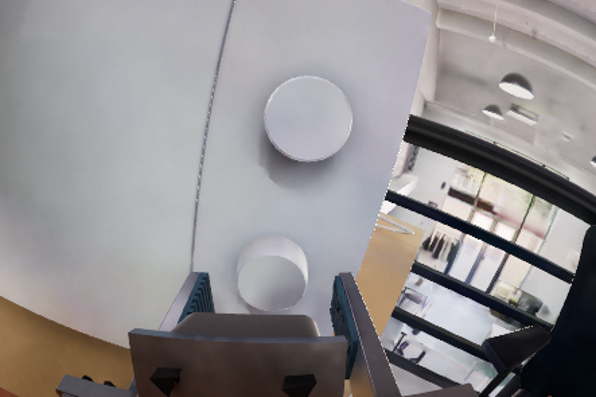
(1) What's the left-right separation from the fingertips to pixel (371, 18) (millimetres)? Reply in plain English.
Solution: To line the gripper up with pixel (371, 18), it needs to move 46 mm right.
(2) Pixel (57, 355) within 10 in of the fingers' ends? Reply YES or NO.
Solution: YES
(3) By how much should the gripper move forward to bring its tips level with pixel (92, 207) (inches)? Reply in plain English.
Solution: Along the tool axis, pixel (92, 207) sits beyond the tool tip by 1.0 in.
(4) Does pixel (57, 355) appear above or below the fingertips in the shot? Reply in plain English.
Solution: Pixel (57, 355) appears below the fingertips in the shot.
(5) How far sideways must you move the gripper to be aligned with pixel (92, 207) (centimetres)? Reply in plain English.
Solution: The arm's lateral step to align the jaws with pixel (92, 207) is 10.3 cm left.
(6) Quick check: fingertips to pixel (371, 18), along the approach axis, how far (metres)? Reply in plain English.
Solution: Pixel (371, 18) lies ahead of the gripper tips, along the gripper axis, by 0.025 m.
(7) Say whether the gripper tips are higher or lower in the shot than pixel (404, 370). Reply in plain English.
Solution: In the shot, the gripper tips appear higher than pixel (404, 370).
